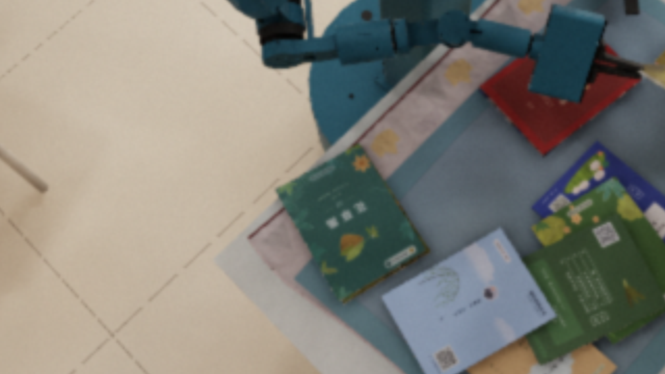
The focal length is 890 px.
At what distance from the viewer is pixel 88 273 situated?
2.34 metres

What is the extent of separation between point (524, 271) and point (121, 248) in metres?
1.25

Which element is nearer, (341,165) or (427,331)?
(427,331)

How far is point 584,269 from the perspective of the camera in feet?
4.75

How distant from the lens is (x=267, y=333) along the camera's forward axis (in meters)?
2.25

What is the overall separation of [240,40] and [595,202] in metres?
1.34

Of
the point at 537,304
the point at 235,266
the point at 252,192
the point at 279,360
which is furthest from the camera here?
the point at 252,192

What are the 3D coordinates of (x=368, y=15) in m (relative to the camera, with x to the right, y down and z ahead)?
(0.090, -0.423, 2.202)

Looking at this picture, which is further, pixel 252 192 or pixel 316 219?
pixel 252 192

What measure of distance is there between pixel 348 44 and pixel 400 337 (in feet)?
1.61

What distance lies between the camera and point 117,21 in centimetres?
259.4

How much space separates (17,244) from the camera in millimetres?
2390

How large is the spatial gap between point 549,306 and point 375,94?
0.85m

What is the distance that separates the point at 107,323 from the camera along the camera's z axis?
90.31 inches

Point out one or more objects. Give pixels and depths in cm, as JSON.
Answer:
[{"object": "dark green book", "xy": [589, 260], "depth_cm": 145.2}, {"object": "teal book", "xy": [346, 250], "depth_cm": 150.5}, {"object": "light blue book", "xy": [468, 318], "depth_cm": 144.2}]

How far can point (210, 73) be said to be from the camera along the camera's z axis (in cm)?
250.9

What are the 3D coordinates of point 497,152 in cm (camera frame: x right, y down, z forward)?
(28.8, -6.0, 155.0)

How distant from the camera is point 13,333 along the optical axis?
230.8 cm
